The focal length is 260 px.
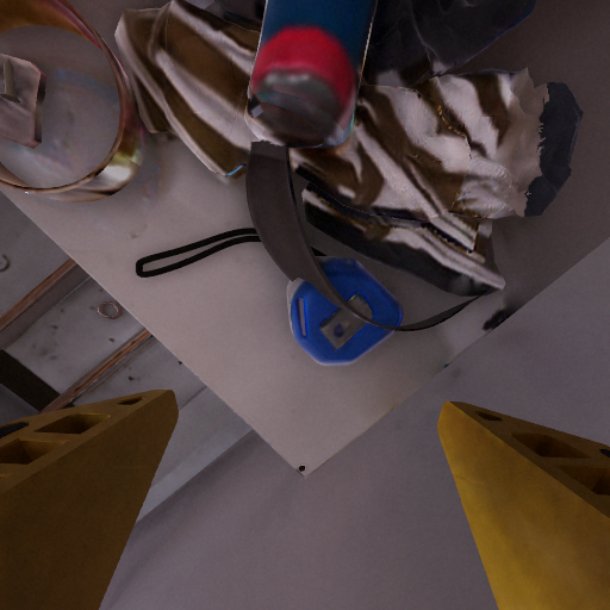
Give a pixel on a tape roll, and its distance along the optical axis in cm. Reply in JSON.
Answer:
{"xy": [56, 14], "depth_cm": 12.0}

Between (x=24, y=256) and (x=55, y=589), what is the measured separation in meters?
0.41

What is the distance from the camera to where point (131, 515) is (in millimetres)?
74

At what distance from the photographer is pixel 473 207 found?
15.7cm

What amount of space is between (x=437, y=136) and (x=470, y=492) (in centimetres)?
15.9

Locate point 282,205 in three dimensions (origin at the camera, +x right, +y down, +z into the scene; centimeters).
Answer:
(-1.1, -4.9, 12.8)

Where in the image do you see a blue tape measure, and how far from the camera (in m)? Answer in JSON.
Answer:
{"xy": [343, 332], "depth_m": 0.148}

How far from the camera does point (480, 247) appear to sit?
0.17m

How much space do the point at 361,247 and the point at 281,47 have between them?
0.10 metres

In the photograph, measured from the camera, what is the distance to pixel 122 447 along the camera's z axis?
2.70 inches

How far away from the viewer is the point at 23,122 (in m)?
0.13

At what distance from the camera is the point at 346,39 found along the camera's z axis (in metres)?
0.08

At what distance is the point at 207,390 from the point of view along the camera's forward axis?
357 mm

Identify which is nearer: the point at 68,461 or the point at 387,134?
the point at 68,461

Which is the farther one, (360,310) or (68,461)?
(360,310)

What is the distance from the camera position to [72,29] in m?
0.13

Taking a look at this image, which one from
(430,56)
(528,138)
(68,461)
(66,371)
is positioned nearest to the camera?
(68,461)

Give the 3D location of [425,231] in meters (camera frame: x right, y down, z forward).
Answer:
(0.078, -0.047, 0.166)

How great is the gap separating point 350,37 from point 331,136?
0.090 ft
